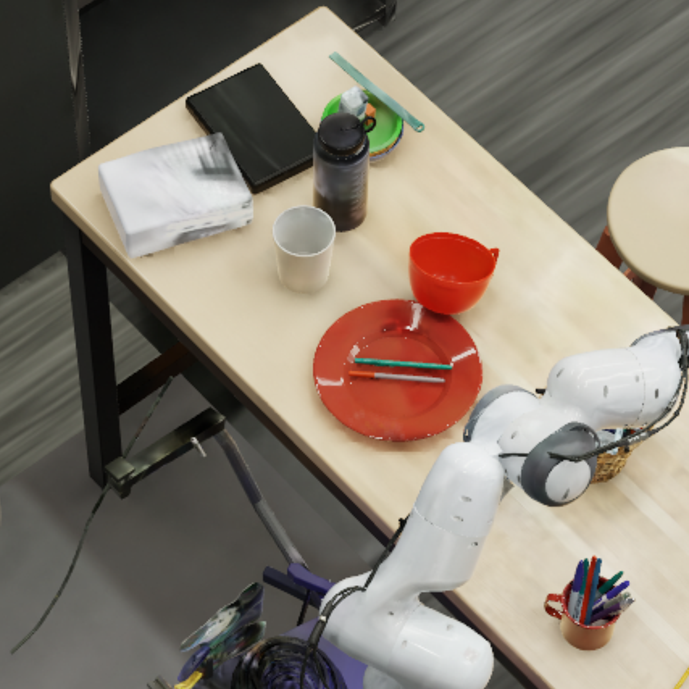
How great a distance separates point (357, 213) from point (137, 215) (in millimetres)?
354

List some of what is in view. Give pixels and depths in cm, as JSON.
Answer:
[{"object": "dark water bottle", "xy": [344, 210], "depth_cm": 464.6}, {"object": "translucent teal strip", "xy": [415, 123], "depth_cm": 475.4}, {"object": "red container", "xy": [455, 262], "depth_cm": 463.4}, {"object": "red plate", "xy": [425, 331], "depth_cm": 457.3}]

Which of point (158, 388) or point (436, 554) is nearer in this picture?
point (436, 554)

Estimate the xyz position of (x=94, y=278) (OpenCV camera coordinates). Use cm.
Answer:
(-42.5, -11.2, 492.4)

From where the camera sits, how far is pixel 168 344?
5687 mm

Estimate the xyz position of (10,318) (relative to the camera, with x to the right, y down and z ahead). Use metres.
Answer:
(-0.658, -0.051, 5.713)

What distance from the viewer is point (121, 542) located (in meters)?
5.437

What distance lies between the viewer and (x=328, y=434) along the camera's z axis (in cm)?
448.1

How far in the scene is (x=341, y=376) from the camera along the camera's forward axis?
14.842ft

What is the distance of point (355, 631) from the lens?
12.991 feet

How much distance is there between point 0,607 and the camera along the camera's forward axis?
5356 millimetres

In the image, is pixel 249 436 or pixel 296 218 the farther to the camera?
pixel 249 436

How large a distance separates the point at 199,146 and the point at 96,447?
0.889 meters

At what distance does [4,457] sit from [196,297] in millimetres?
1049

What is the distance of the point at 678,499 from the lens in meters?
4.429

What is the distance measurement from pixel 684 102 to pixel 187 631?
5.263 ft

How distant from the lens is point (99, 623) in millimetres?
5342

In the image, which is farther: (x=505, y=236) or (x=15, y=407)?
(x=15, y=407)
